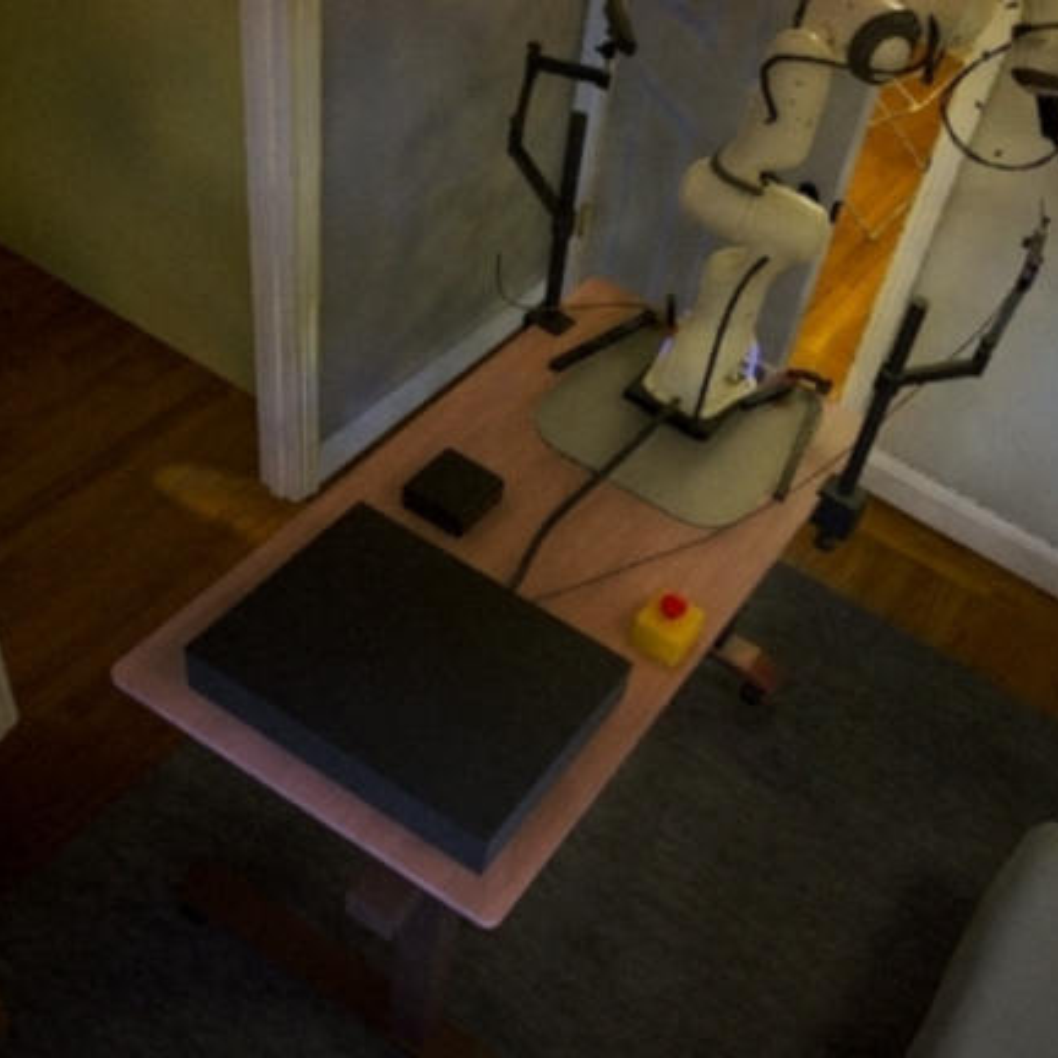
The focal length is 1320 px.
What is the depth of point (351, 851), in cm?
249.8
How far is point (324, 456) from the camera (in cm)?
305.7
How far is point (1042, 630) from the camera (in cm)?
330.1
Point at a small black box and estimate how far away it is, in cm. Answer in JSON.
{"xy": [456, 510], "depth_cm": 201.1}
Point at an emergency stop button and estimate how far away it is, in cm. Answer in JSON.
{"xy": [669, 623], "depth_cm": 194.2}
